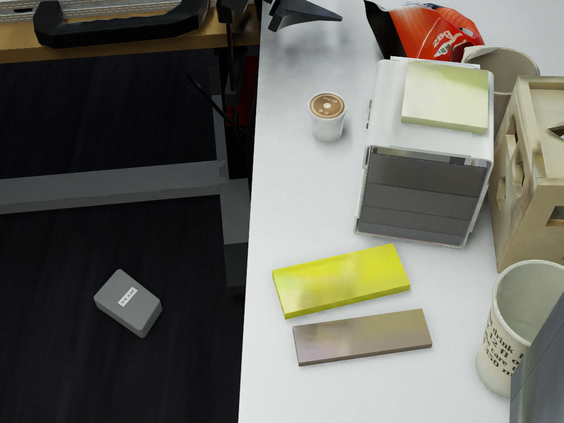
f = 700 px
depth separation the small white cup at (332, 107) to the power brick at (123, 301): 28.7 inches.
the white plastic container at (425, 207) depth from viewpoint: 26.6 inches.
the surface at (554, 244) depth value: 26.4 inches.
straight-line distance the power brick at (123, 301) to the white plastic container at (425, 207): 39.1 inches.
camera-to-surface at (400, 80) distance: 26.9 inches.
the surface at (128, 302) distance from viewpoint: 59.9 inches.
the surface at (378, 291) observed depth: 27.1 inches.
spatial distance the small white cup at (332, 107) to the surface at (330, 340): 10.8 inches.
